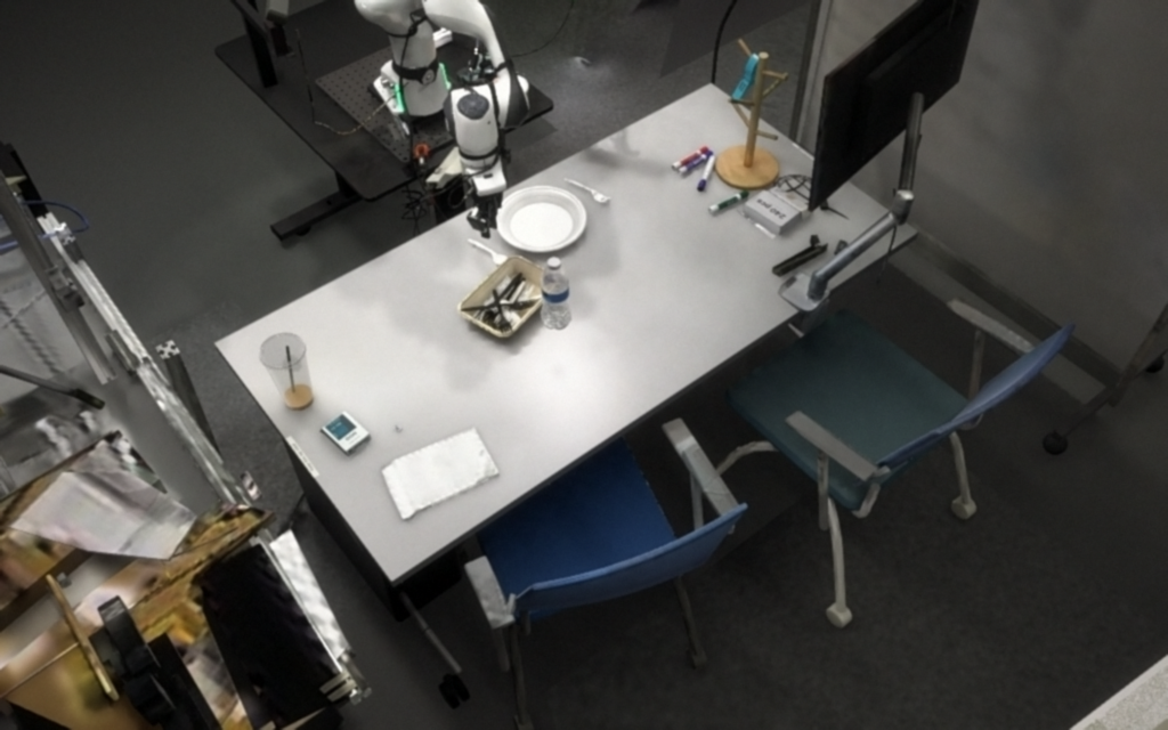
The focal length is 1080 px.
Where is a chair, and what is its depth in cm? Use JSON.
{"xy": [529, 576], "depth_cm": 239.0}
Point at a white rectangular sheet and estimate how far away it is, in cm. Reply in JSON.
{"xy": [461, 472], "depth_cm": 221.7}
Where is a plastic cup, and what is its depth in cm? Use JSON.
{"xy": [298, 390], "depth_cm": 226.7}
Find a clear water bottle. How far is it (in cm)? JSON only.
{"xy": [559, 295], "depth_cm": 236.6}
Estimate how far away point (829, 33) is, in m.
3.342
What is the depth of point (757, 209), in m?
2.659
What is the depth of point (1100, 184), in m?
2.832
